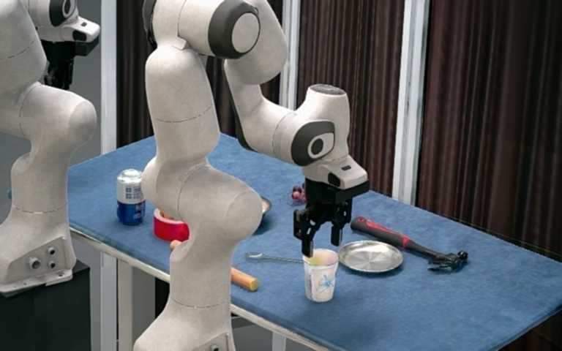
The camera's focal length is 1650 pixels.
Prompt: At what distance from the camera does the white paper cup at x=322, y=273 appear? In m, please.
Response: 3.24

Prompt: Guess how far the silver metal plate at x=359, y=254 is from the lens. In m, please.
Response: 3.46

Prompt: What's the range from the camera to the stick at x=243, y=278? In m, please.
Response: 3.31

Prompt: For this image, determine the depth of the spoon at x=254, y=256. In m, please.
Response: 3.44

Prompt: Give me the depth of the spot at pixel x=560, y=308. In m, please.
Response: 3.30

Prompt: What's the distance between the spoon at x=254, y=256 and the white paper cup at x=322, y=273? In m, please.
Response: 0.24

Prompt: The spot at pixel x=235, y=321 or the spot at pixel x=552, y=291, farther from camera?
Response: spot at pixel x=235, y=321

